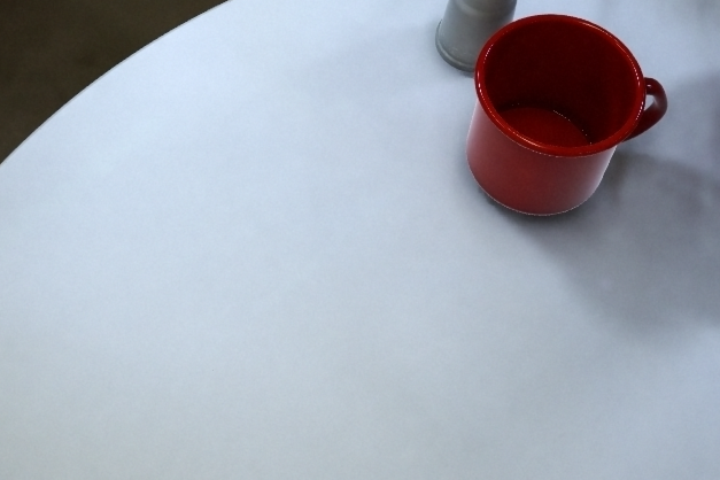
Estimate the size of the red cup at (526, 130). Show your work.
Actual size ≈ 11.2 cm
Edge pixels: (478, 184), (614, 35)
Size in the image = √((614 - 478)² + (184 - 35)²) = 202 px
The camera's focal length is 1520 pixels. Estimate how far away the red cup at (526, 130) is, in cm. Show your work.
Depth = focal length · actual size / size in the image = 1520 · 11.2 / 202 = 84.3 cm
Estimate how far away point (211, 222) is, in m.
0.85
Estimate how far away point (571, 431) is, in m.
0.80
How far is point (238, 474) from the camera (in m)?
0.78
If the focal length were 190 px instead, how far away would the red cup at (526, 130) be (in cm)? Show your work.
Depth = focal length · actual size / size in the image = 190 · 11.2 / 202 = 10.5 cm
